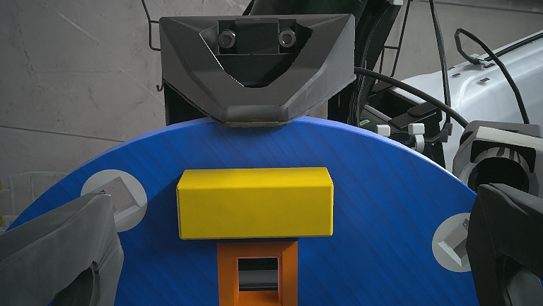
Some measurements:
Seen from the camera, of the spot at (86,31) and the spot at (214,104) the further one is the spot at (86,31).
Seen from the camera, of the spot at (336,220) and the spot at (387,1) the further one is the spot at (387,1).
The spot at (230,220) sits 0.12 m from the camera.
